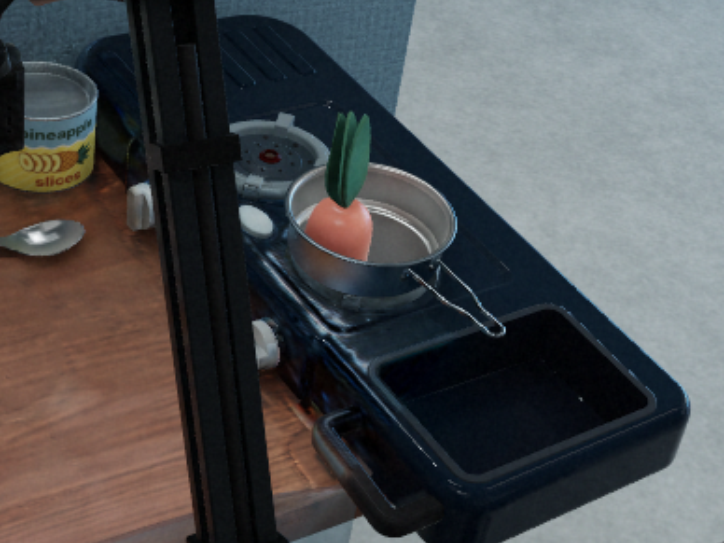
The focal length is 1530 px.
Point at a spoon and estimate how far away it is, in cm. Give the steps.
Pixel: (28, 239)
Opposite edges: (7, 248), (83, 229)
Size in the image = sqrt((83 - 7)**2 + (248 - 229)**2) = 78 px
Real size ~ 4.4 cm
Distance from the camera = focal length * real size / size in the image = 1530 * 4.4 / 78 = 86.3 cm
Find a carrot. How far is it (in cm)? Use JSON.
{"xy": [344, 178], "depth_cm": 83.6}
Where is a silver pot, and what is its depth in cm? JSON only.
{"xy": [396, 258], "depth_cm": 88.8}
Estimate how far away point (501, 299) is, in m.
0.895
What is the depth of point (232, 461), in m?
0.466
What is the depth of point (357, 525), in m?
1.711
